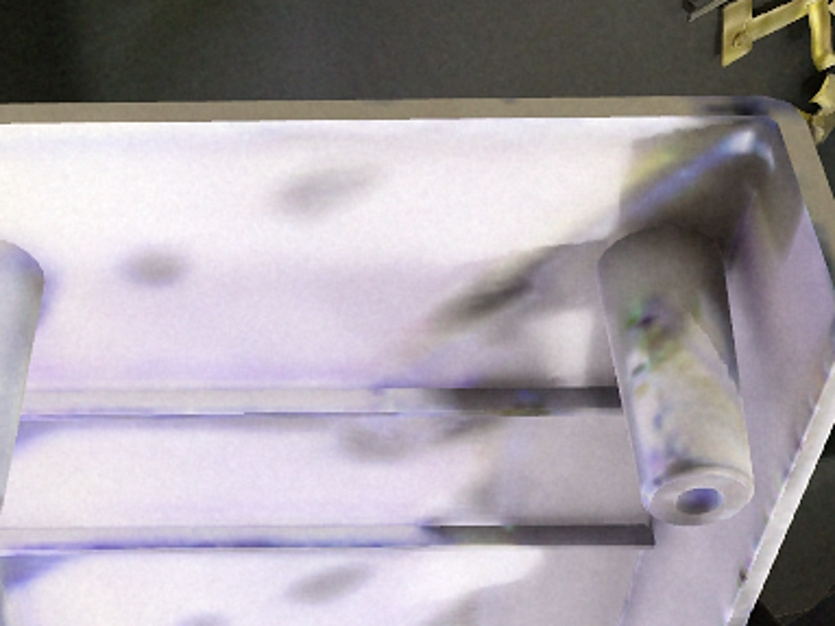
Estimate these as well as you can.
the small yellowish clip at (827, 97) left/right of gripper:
right
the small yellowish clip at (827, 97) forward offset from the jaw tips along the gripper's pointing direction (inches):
8.1
